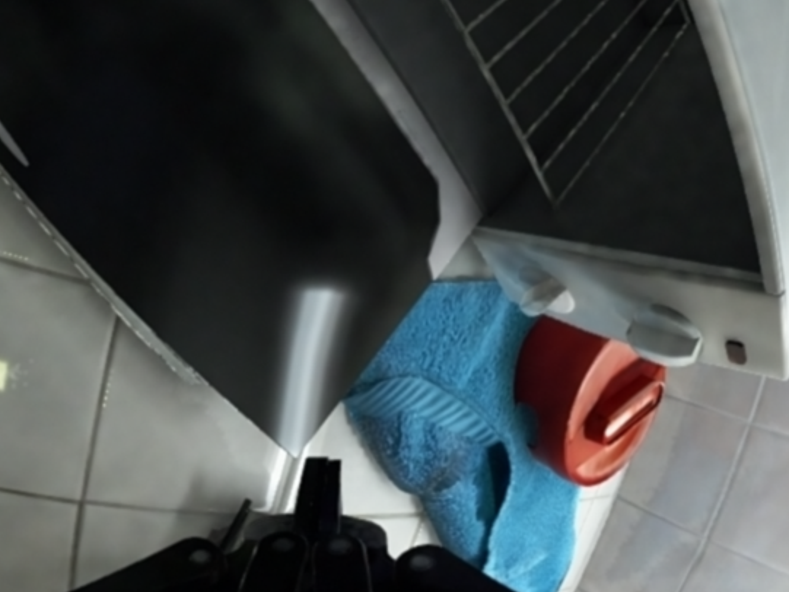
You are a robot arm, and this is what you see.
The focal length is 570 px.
Which way should you move, and how far in each direction, so you point directly at the spot at pixel (108, 88)? Roughly is fine.
Answer:
Left 8 centimeters and up 12 centimeters
Gripper-to-spot at pixel (172, 18) alignment offset, please. Roughly is fine.
Answer:
Left 6 centimeters and up 15 centimeters
is the gripper right of the spot at pixel (512, 481)
Reply YES or NO.
Answer:
NO
